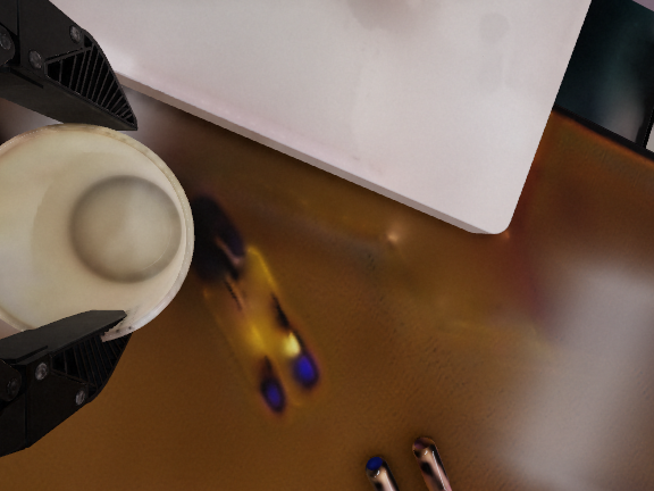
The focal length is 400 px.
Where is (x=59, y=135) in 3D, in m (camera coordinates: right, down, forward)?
(-0.099, -0.041, 0.139)

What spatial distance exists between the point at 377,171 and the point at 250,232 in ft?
0.298

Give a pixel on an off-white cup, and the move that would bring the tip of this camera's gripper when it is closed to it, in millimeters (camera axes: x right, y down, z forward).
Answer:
[40, 241], offset (-41, 4, -4)

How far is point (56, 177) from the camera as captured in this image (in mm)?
174

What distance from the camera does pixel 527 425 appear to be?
13.23 inches

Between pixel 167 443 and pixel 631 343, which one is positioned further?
pixel 631 343

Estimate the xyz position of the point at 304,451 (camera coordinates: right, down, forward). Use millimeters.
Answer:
(-17, 146, 283)

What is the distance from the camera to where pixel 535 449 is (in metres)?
0.340

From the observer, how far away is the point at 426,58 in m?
0.260

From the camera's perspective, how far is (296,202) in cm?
27.1

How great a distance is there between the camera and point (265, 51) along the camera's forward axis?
230 millimetres

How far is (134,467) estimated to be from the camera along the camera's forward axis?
0.820ft

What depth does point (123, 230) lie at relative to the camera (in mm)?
219

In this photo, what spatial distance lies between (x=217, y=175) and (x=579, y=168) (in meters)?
0.278

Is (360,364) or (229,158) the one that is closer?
(229,158)

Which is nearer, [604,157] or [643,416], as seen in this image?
[604,157]

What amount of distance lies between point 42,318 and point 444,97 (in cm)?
25.2

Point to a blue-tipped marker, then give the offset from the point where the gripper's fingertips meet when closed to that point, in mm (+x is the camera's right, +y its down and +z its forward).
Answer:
(382, 468), offset (134, 160, 101)

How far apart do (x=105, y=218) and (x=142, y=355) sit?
9.2 centimetres
